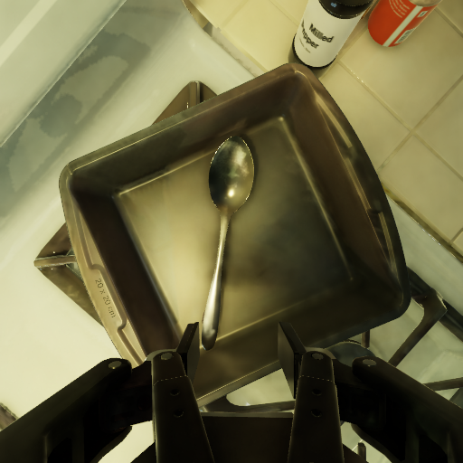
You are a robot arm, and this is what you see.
Relative to the gripper's current aim, how far over and up or down is the silver spoon at pixel (222, 187)?
=> left: 0.012 m / up: 0.101 m
Is the gripper going to be short of the silver spoon at pixel (222, 187) even after moving 0.18 m in the direction it points?
=> no
on the wrist cam picture how far up or down is the burner grate at pixel (418, 286) from where the fingers aim
=> up: 0.002 m
